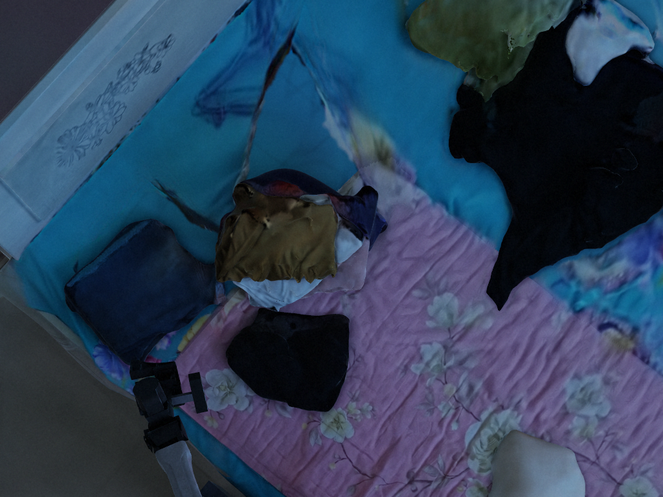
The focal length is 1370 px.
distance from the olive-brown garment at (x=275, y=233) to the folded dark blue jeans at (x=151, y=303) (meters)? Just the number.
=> 0.36
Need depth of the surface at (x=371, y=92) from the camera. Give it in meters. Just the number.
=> 3.30
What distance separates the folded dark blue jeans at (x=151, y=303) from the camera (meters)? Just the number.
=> 3.15
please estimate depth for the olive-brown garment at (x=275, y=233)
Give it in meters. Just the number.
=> 3.01
